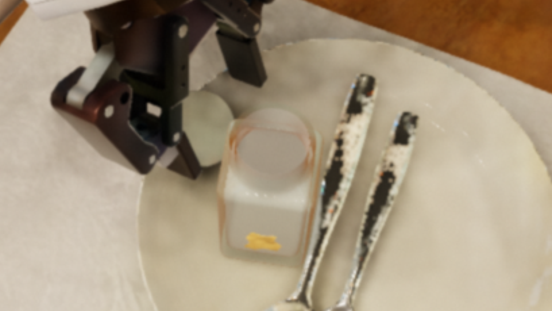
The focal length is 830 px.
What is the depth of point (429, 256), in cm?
44.3
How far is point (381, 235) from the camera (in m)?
0.449
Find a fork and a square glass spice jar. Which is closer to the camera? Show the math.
Fork: at (383, 198), depth ≈ 44.7 cm
Square glass spice jar: at (280, 207), depth ≈ 36.9 cm
Comparison: 36.9 < 44.7
Answer: square glass spice jar
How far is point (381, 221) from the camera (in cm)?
44.0
